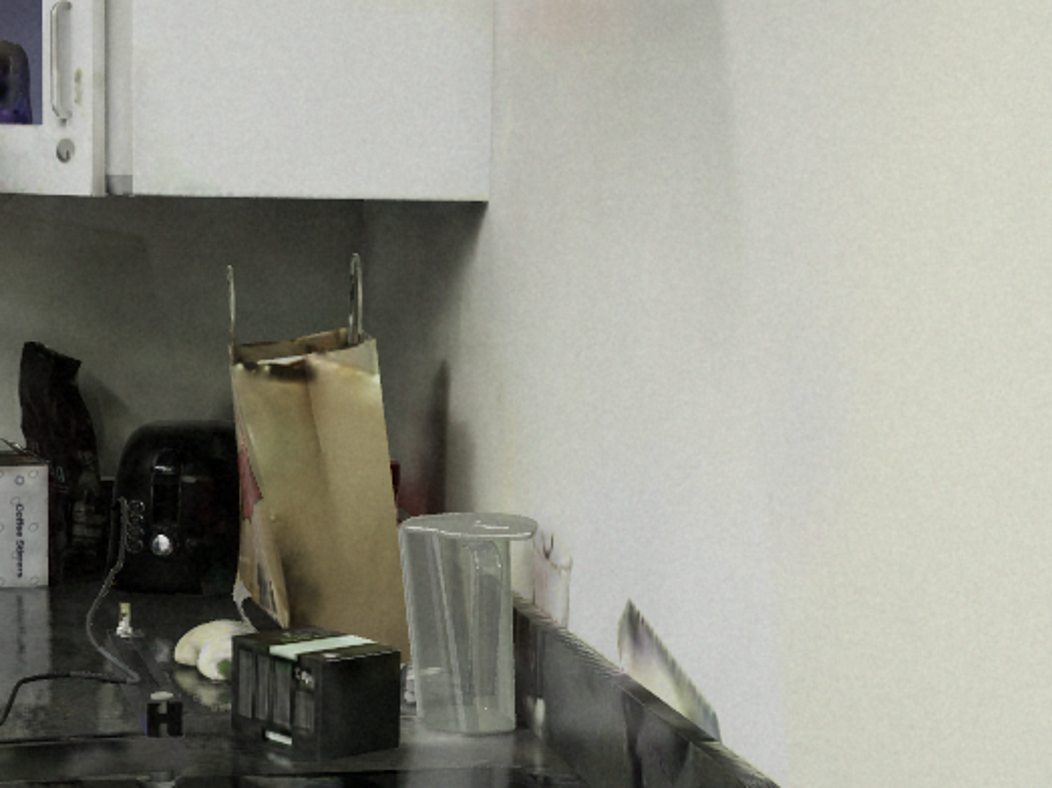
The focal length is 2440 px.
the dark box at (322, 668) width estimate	0.15m
